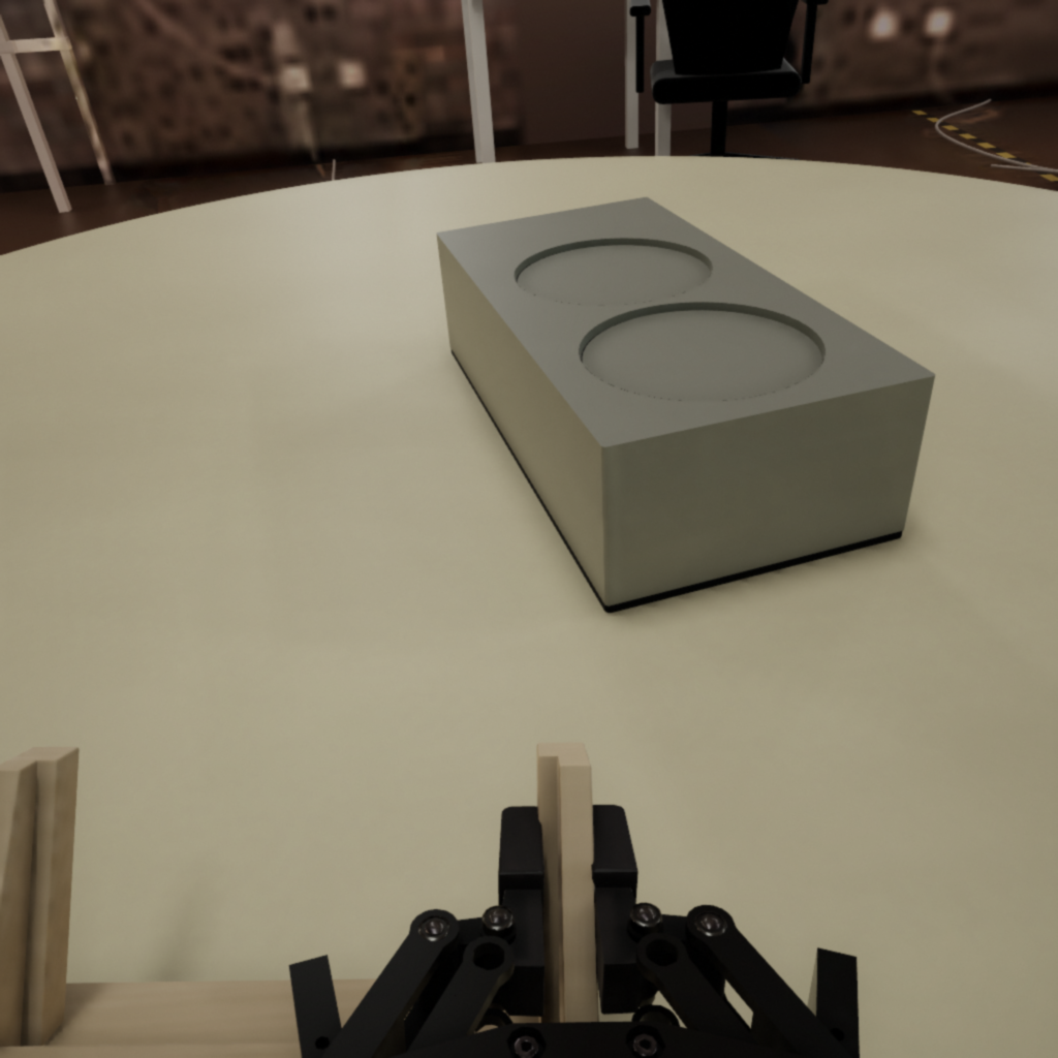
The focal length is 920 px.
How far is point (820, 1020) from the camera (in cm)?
13.1
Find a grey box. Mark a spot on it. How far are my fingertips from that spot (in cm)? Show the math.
Where the fingertips would meet: pixel (561, 840), depth ≈ 17.3 cm
Grey box: pixel (577, 317), depth ≈ 37.0 cm
Ahead = object depth − fingertip depth = 37.0 − 17.3 = 19.7 cm
Right of the fingertips ≈ 1.3 cm
Down from the fingertips ≈ -14.4 cm
Distance = √(ahead² + right² + down²) = √(19.7² + 1.3² + (-14.4)²) = 24.4 cm
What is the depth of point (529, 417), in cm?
36.6
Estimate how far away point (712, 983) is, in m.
0.14
